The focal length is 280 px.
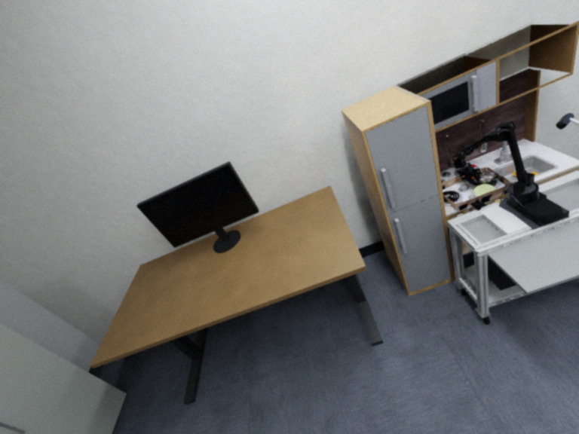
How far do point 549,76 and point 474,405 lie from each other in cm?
178.3

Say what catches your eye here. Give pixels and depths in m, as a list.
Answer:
- fridge door (429,246): 1.594 m
- microwave door (463,100): 1.273 m
- freezer door (404,148): 1.245 m

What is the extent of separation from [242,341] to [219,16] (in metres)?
2.014

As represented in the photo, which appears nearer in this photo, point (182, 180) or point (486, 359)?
point (486, 359)

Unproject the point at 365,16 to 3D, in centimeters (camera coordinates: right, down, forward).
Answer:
(36.2, -95.9, 134.4)

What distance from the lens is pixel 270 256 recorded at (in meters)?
1.535

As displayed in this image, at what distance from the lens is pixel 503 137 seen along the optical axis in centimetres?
115.7

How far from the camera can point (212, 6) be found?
4.181 feet

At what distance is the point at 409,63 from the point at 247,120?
0.910 metres

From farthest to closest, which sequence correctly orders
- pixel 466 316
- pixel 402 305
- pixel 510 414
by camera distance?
pixel 402 305 > pixel 466 316 > pixel 510 414

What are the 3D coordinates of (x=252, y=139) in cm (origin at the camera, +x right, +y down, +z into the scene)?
(-21.2, -45.2, 163.0)

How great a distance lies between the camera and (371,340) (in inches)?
65.96

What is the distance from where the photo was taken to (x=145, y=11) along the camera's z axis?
126.5 centimetres

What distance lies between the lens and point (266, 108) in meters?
1.543

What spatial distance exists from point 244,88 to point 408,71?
0.877 metres

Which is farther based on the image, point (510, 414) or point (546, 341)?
point (546, 341)

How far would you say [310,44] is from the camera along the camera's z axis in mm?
1391

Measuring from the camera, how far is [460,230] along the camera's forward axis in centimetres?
135.6
